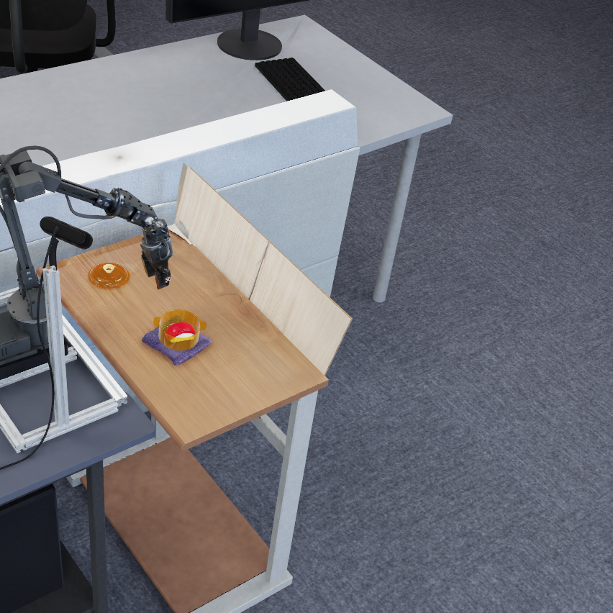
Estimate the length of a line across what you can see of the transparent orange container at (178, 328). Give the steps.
Physical size ≈ 9.3 cm
Edges: (158, 316), (197, 341)
Size in pixels = √((197 - 158)² + (341 - 316)²) = 46 px
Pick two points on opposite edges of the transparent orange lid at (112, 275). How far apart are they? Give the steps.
Physical size ≈ 8.8 cm
Edges: (87, 275), (129, 275)
Size in pixels = 129 - 87 = 42 px
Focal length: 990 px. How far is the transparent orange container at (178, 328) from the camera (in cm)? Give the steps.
Distance from the camera = focal length · physical size / size in pixels = 990 · 9.3 / 46 = 200.2 cm
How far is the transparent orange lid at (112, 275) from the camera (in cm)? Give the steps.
Distance from the camera = focal length · physical size / size in pixels = 990 · 8.8 / 42 = 207.4 cm
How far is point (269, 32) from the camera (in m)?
3.124
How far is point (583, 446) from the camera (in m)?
2.921
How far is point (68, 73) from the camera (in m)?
2.790
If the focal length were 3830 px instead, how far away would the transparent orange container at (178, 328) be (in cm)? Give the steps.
Distance from the camera = focal length · physical size / size in pixels = 3830 · 9.3 / 46 = 774.3 cm
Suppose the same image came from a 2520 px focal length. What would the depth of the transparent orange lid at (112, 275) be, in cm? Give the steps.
Distance from the camera = focal length · physical size / size in pixels = 2520 · 8.8 / 42 = 528.0 cm
